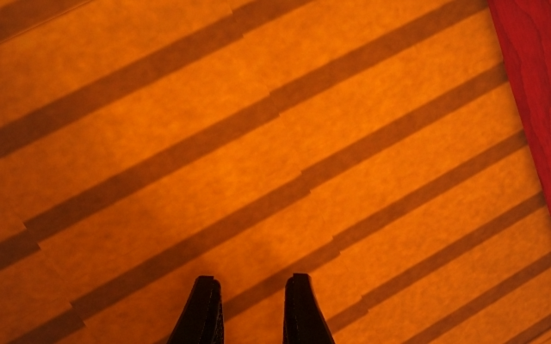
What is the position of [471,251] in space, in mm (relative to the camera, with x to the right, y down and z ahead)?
(72, 29, 183)

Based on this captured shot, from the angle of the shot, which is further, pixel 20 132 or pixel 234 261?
pixel 234 261

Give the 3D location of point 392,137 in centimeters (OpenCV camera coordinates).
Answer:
(3.9, -1.2, 16.5)

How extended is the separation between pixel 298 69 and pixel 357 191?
0.150 feet

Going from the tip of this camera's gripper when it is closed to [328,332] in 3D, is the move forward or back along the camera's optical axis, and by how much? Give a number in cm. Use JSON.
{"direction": "back", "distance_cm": 2.3}

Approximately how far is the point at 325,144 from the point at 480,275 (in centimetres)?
8.2

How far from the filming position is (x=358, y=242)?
17.0 cm

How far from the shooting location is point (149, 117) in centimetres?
14.4

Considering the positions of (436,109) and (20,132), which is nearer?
(20,132)

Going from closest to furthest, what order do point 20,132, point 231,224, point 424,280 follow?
point 20,132 < point 231,224 < point 424,280

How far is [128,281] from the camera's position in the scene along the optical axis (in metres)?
0.153

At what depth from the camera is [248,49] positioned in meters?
0.147

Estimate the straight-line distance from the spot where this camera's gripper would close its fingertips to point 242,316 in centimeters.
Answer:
3.6

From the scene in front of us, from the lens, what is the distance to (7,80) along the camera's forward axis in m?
0.133

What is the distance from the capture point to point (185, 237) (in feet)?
0.508

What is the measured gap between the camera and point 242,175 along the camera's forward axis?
0.508 feet

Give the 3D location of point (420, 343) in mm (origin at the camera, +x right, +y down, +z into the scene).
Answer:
(55, 65, 186)

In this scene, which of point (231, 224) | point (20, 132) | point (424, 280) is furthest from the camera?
point (424, 280)

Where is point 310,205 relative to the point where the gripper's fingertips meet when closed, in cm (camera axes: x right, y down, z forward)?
(1.7, -2.3, 3.0)

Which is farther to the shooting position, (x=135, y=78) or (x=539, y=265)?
(x=539, y=265)

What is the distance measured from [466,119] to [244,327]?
10.4 cm

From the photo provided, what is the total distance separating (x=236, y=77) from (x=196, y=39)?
0.016 m

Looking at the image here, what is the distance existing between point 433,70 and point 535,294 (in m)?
0.102

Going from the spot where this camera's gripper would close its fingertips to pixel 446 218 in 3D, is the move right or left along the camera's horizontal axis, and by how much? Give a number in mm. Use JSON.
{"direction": "right", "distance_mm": 67}

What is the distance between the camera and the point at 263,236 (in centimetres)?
16.1

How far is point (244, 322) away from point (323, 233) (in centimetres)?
4.0

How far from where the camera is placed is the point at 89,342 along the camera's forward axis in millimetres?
155
